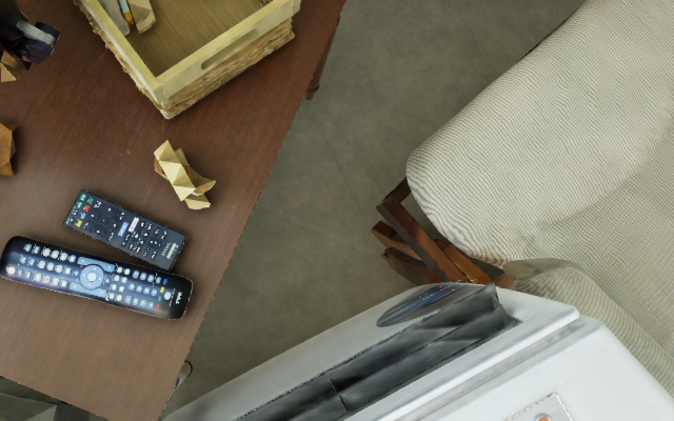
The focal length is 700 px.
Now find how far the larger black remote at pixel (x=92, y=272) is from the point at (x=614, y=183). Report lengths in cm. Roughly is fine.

73 cm

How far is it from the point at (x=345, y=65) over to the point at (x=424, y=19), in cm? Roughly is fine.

21 cm

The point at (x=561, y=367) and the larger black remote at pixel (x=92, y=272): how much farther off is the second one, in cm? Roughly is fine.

17 cm

